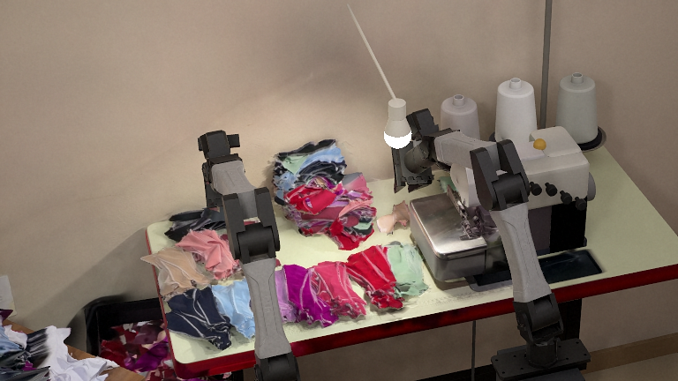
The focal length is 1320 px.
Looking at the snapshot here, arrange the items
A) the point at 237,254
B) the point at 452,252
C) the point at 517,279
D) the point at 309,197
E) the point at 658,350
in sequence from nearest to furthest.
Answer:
the point at 237,254 → the point at 517,279 → the point at 452,252 → the point at 309,197 → the point at 658,350

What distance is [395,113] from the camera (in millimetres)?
2803

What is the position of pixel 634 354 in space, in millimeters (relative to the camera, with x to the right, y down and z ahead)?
(874, 488, 3909)

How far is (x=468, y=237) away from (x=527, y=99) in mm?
447

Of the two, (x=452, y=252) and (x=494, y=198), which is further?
(x=452, y=252)

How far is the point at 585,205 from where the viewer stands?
2.951m

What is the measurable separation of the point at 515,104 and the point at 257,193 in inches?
36.51

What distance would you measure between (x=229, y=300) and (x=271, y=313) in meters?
0.409

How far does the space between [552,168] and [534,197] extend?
7.9 centimetres

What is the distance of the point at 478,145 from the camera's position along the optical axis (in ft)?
8.847

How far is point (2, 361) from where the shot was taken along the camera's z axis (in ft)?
8.688

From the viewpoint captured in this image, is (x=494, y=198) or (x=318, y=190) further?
(x=318, y=190)

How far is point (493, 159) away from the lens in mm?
2689

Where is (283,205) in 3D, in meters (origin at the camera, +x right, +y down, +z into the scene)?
(-0.133, 0.035, 3.194)

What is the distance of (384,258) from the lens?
3022mm

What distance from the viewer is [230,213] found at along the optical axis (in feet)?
8.212

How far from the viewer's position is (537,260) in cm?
266.9

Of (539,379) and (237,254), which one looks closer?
(237,254)

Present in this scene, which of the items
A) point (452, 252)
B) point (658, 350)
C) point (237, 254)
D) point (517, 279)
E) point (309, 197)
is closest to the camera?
point (237, 254)

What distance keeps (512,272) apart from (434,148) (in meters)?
0.331

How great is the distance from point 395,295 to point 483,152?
0.452 metres

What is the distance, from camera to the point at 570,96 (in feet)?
10.544

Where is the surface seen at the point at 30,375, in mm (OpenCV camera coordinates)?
(-611, 366, 2612)
